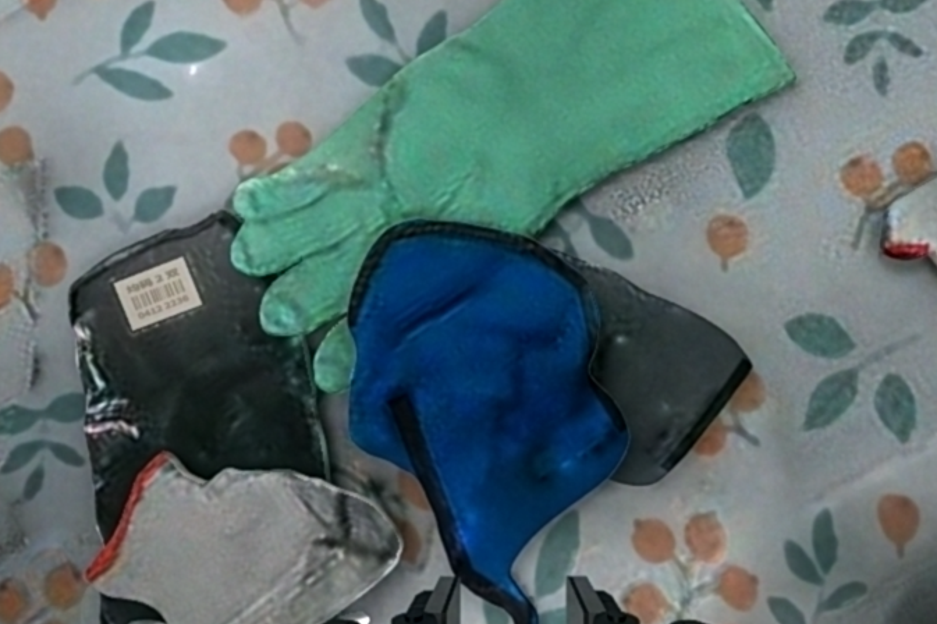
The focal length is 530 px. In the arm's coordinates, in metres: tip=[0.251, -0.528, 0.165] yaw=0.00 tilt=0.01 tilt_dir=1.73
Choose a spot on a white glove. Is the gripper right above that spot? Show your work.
White glove: pixel (227, 610)
Where the gripper would land: (511, 553)
Offset right in the image ≈ -0.126 m
Offset up in the image ≈ -0.020 m
Image right, in the arm's axes = (cos(yaw), sin(yaw)) = (cos(0.00), sin(0.00)) = (1.000, 0.000)
Image up, in the arm's axes = (-sin(yaw), cos(yaw)) = (0.000, 1.000)
Move = offset right × image right + offset up × image up = -0.126 × (1.000, 0.000) + (-0.020) × (0.000, 1.000) = (-0.126, -0.020) m
Target = tip + move = (0.251, -0.528) + (-0.126, -0.020) = (0.125, -0.548) m
Distance to move = √((-0.126)² + (-0.020)²) = 0.128 m
Lined up (within 0.02 m)? 0.128 ≥ 0.02, so no
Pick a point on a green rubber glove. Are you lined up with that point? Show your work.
Green rubber glove: pixel (663, 17)
Where the gripper would land: (511, 553)
Offset right in the image ≈ 0.076 m
Offset up in the image ≈ 0.266 m
Image right, in the arm's axes = (cos(yaw), sin(yaw)) = (cos(0.00), sin(0.00)) = (1.000, 0.000)
Image up, in the arm's axes = (-sin(yaw), cos(yaw)) = (0.000, 1.000)
Move = offset right × image right + offset up × image up = 0.076 × (1.000, 0.000) + 0.266 × (0.000, 1.000) = (0.076, 0.266) m
Target = tip + move = (0.251, -0.528) + (0.076, 0.266) = (0.327, -0.262) m
Distance to move = √(0.076² + 0.266²) = 0.277 m
Lined up (within 0.02 m)? 0.277 ≥ 0.02, so no
